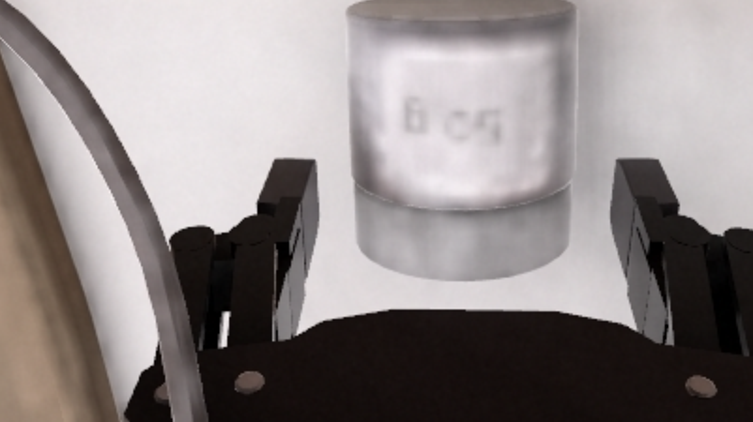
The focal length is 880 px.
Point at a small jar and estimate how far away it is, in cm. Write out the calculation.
Location: (479, 66)
Endpoints: (347, 101), (576, 101)
Apparent size = 576 - 347 = 229 px
Actual size ≈ 4.8 cm
Depth = focal length × actual size / apparent size = 880 × 4.8 / 229 = 18.4 cm
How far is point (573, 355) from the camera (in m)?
0.123
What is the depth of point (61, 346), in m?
0.272
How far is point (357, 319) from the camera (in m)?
0.129
